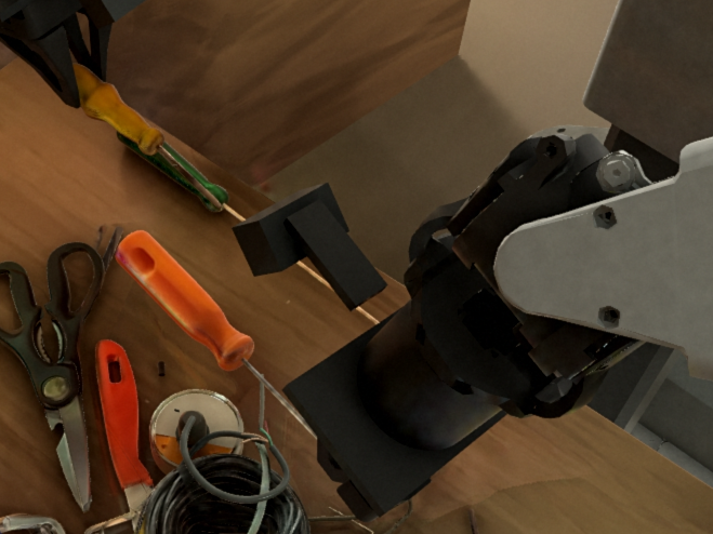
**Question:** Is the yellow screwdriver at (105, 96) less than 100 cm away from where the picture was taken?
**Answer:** yes

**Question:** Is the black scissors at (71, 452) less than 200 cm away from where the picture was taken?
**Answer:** yes

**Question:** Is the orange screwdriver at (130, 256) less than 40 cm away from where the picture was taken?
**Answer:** no

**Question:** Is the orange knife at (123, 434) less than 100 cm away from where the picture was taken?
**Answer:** yes

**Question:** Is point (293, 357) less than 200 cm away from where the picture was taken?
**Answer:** yes

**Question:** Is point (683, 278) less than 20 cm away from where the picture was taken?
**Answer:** no

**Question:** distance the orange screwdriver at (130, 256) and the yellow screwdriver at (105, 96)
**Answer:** roughly 20.8 cm

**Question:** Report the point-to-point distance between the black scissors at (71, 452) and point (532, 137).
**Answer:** roughly 39.0 cm

